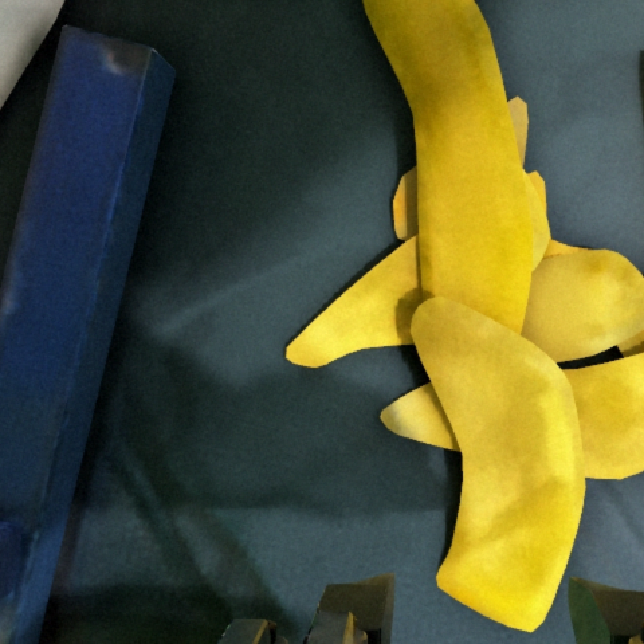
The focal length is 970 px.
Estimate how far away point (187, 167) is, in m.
0.286
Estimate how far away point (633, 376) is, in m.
0.275
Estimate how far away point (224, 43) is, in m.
0.285
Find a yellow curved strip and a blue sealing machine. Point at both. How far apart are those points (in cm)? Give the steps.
Yellow curved strip: pixel (493, 385), depth ≈ 26.9 cm
Blue sealing machine: pixel (66, 338), depth ≈ 25.9 cm
Gap across the image ≈ 11.6 cm
Depth gap = 26.9 - 25.9 = 1.0 cm
Total distance = √(gap across the image² + depth gap²) = √(11.6² + 1.0²) = 11.6 cm
